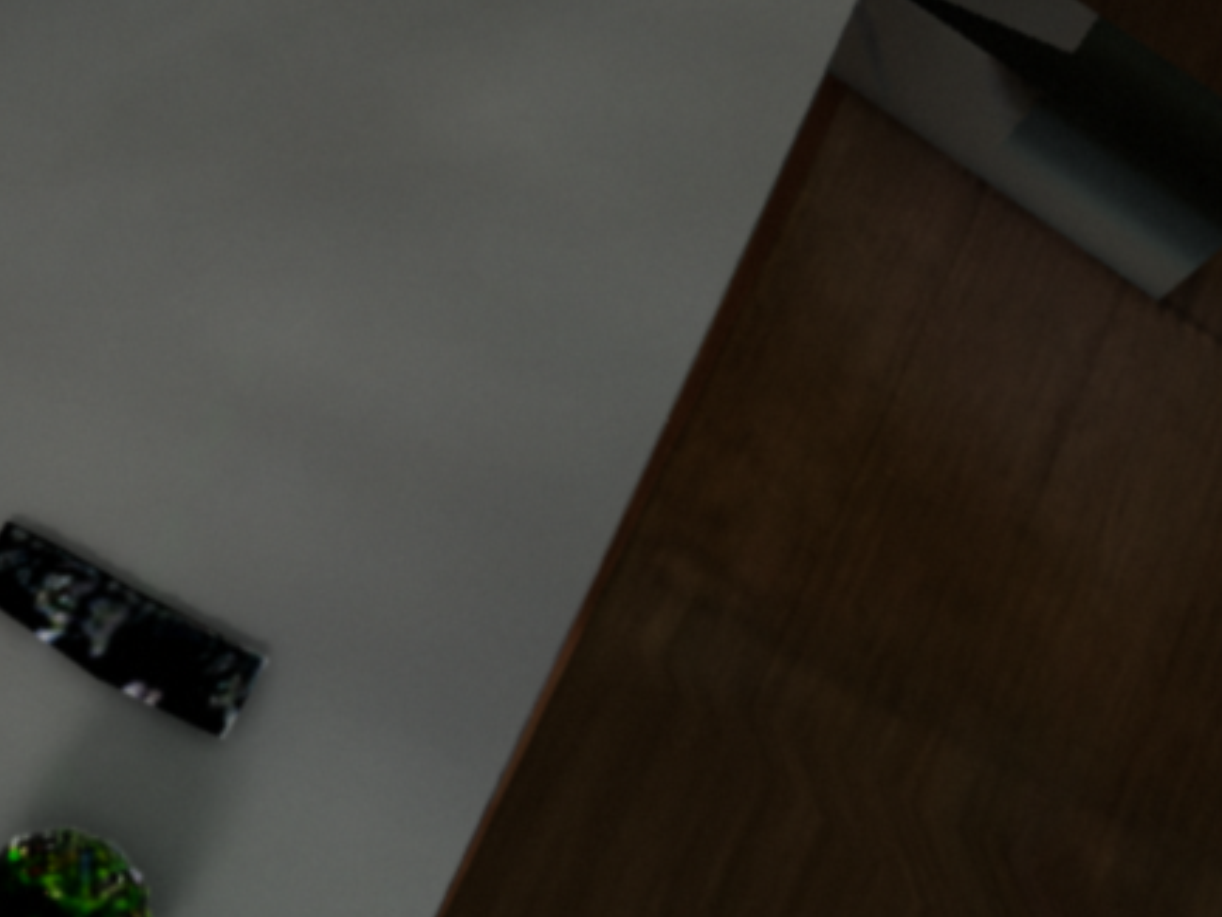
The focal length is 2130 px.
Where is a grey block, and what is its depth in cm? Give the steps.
Position in the image: (969, 46)
Edge pixels: (992, 185), (1103, 19)
Size in the image = √((1103 - 992)² + (185 - 19)²) = 200 px
True size ≈ 16.3 cm
Depth = focal length × true size / size in the image = 2130 × 16.3 / 200 = 173.6 cm
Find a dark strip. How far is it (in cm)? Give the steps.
Position in the image: (128, 636)
Edge pixels: (90, 673), (135, 589)
Size in the image = √((135 - 90)² + (673 - 589)²) = 95 px
True size ≈ 3.5 cm
Depth = focal length × true size / size in the image = 2130 × 3.5 / 95 = 78.5 cm
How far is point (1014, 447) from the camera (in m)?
1.663
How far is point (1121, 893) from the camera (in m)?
1.552
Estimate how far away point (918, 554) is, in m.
1.625
